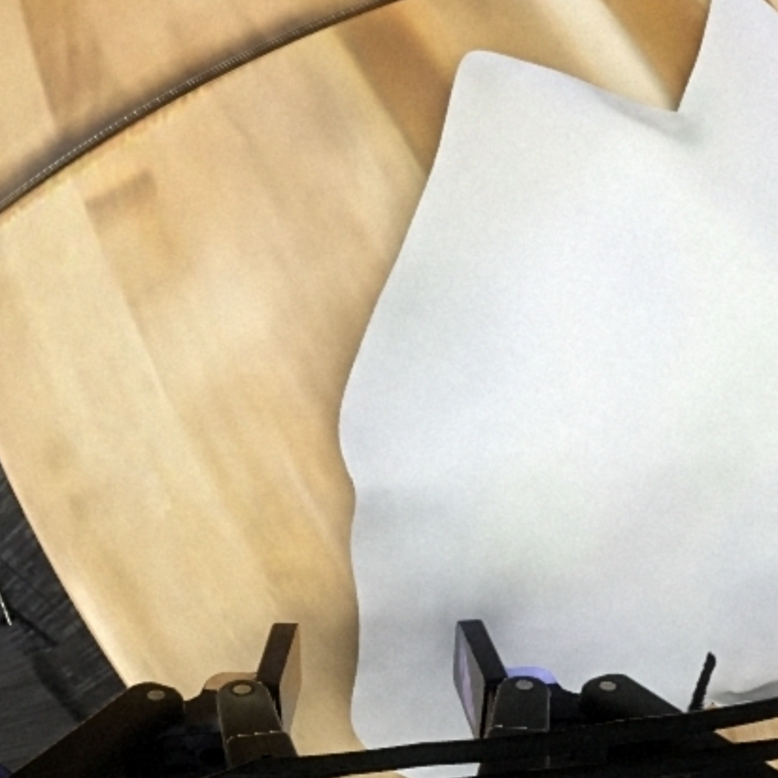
Input: For a straight-on approach to the spot at (512, 310), what lateral and vertical repositioning does the gripper need first? Use centimeters.
Output: 4.0 cm right, 10.2 cm up
Input: How far past the fingertips, in the pointing direction, is the spot at (512, 310)? Use centimeters.
Output: 0.7 cm
